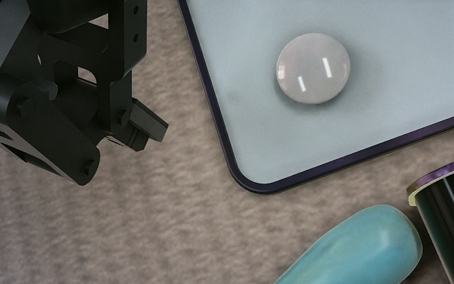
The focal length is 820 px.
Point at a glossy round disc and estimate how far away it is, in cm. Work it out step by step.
Location: (313, 78)
Edge pixels: (286, 95), (339, 42)
Apparent size = sqrt((339 - 286)**2 + (95 - 42)**2) = 75 px
True size ~ 2.9 cm
Distance from the camera = focal length * true size / apparent size = 820 * 2.9 / 75 = 31.7 cm
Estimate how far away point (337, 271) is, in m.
0.287
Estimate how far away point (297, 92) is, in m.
0.322
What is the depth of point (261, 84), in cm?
33.6
